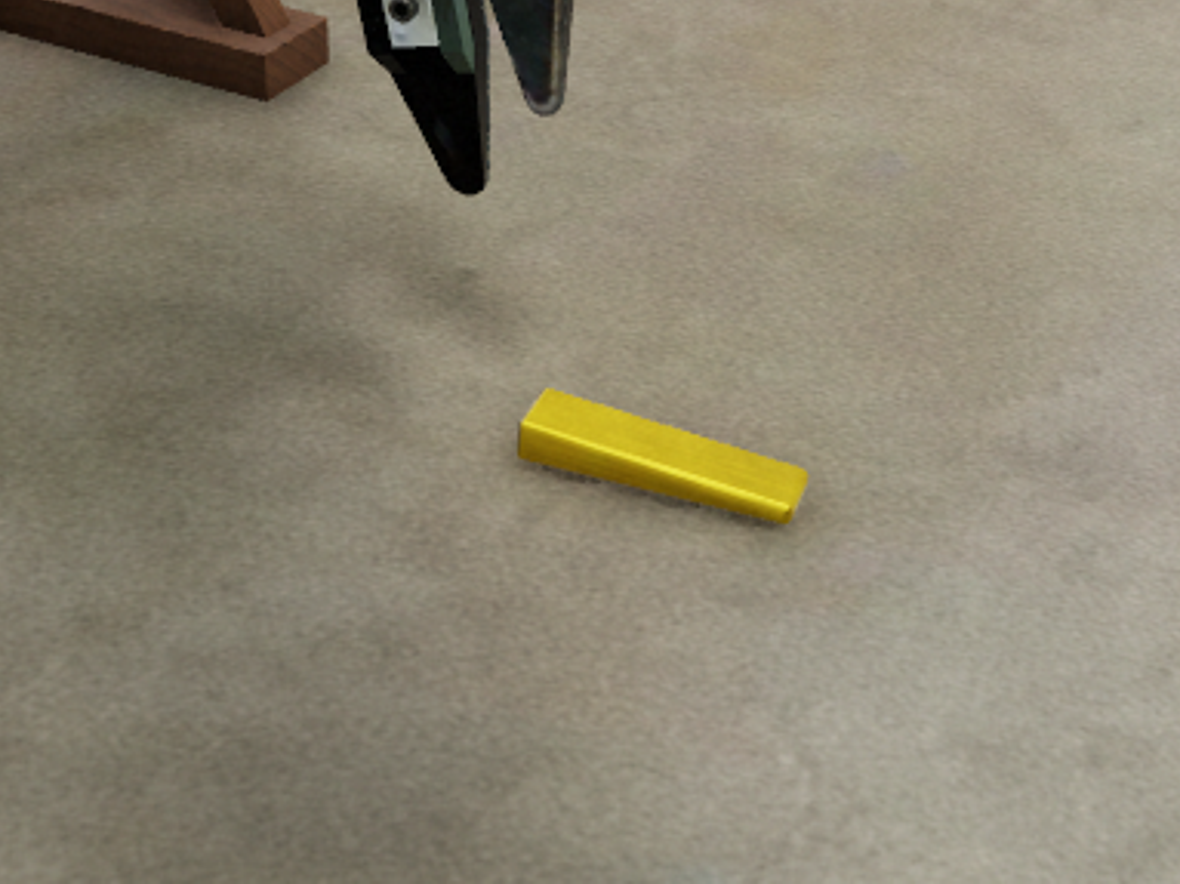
**Question:** Measure longest side of the yellow block at (756, 494). (Unit: m) Roughly is fine. Format: JSON
**Answer:** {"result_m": 0.07}

